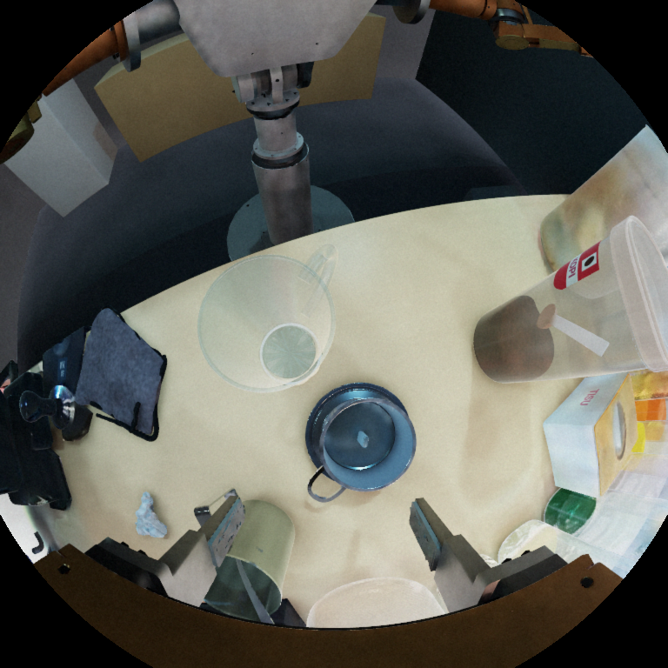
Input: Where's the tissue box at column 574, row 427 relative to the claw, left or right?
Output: Looks like right.
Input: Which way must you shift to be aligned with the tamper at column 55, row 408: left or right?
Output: Left.
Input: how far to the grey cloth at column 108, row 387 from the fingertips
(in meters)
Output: 0.271 meters from the fingertips.
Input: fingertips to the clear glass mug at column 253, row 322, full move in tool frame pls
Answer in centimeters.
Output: Go 5.6 centimeters left, 10.5 centimeters up and 7.4 centimeters forward.
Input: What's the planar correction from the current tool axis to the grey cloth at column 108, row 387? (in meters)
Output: It's 0.249 meters left and 0.038 meters up.
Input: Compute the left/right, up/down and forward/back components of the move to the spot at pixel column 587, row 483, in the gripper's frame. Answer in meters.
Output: The hand-frame displacement from the fingertips to the spot at pixel column 587, row 483 is 0.293 meters right, 0.076 meters down and 0.058 meters forward.
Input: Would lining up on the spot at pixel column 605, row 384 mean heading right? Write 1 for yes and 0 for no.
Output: 1
